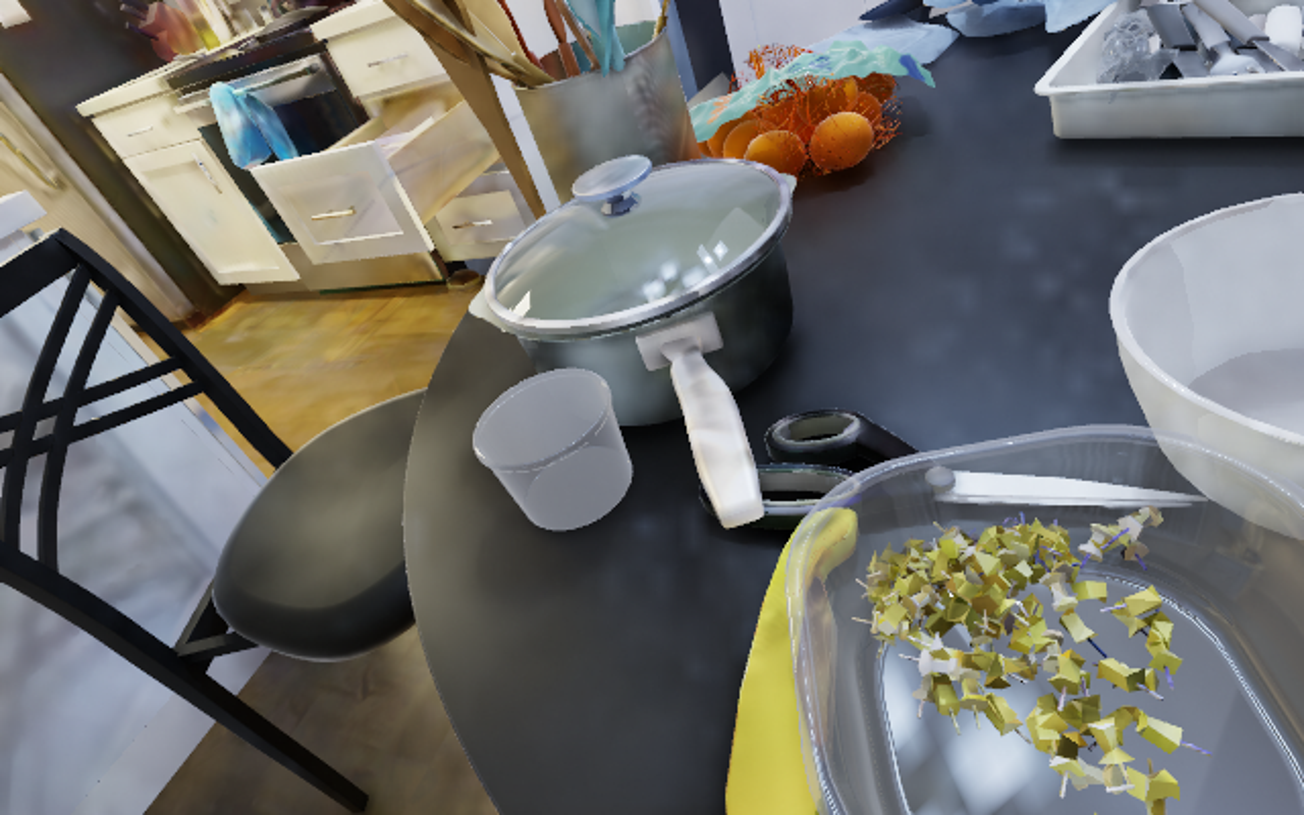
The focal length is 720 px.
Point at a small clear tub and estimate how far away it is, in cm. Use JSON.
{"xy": [569, 430], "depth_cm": 36.9}
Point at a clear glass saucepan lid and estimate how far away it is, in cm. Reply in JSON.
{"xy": [710, 227], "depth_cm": 40.6}
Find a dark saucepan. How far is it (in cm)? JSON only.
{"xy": [685, 359], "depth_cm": 36.1}
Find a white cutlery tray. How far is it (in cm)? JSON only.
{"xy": [1190, 111], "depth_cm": 48.7}
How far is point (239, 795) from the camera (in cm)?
121.3
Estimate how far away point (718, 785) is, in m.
0.271
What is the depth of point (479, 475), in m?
0.462
